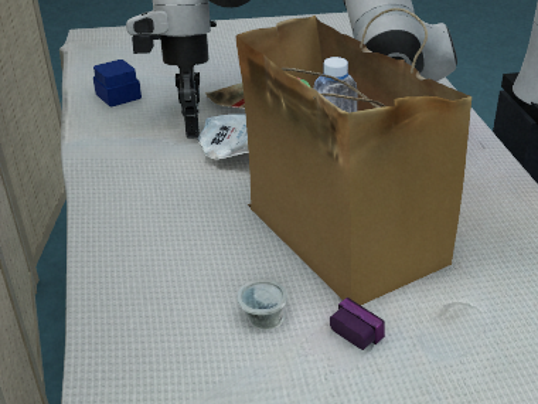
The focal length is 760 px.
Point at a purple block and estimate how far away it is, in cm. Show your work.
Location: (351, 318)
Opposite edges: (337, 311), (380, 340)
Size in the image = √((380 - 337)² + (340 - 311)²) = 52 px
Actual size ≈ 6.4 cm
Depth = focal length × actual size / size in the image = 760 × 6.4 / 52 = 93.5 cm
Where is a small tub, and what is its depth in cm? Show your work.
Location: (278, 318)
Opposite edges: (250, 321), (285, 316)
Size in the image = √((285 - 250)² + (321 - 316)²) = 35 px
Actual size ≈ 4.4 cm
Depth = focal length × actual size / size in the image = 760 × 4.4 / 35 = 95.5 cm
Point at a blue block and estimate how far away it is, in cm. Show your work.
Location: (116, 75)
Opposite edges: (110, 60), (121, 103)
Size in the image = √((121 - 110)² + (103 - 60)²) = 44 px
Actual size ≈ 8.4 cm
Depth = focal length × actual size / size in the image = 760 × 8.4 / 44 = 145.1 cm
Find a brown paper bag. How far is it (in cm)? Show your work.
Location: (323, 175)
Opposite edges: (350, 36), (370, 300)
Size in the image = √((370 - 350)² + (300 - 36)²) = 265 px
Actual size ≈ 35.0 cm
Depth = focal length × actual size / size in the image = 760 × 35.0 / 265 = 100.4 cm
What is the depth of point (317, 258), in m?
1.005
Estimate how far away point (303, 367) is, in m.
0.888
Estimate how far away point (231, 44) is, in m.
1.623
